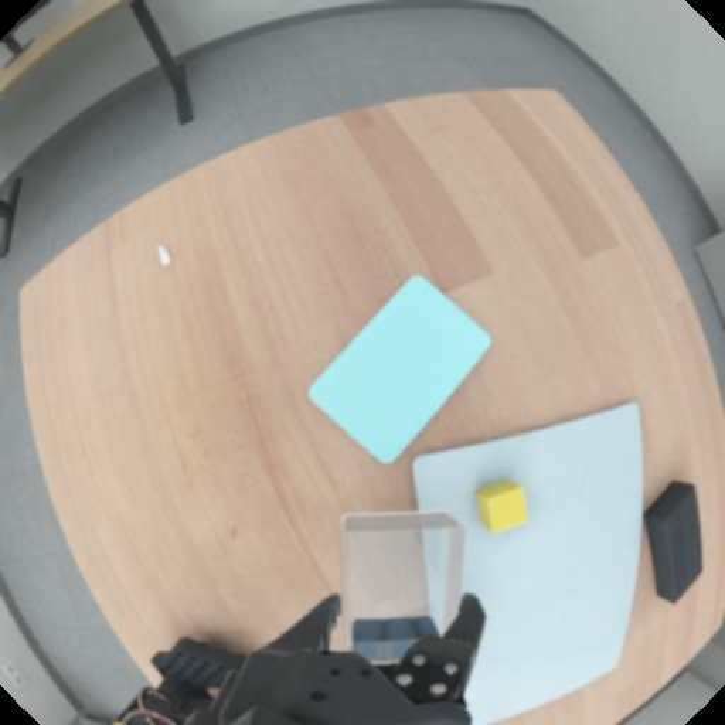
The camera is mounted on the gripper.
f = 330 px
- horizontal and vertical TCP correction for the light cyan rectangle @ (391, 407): 0.01 meters right, then 0.10 meters up.
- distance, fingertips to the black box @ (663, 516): 0.24 meters.
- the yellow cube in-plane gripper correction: 0.08 meters right, then 0.04 meters up.
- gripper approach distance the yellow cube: 0.03 meters.
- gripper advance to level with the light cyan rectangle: 0.06 meters.
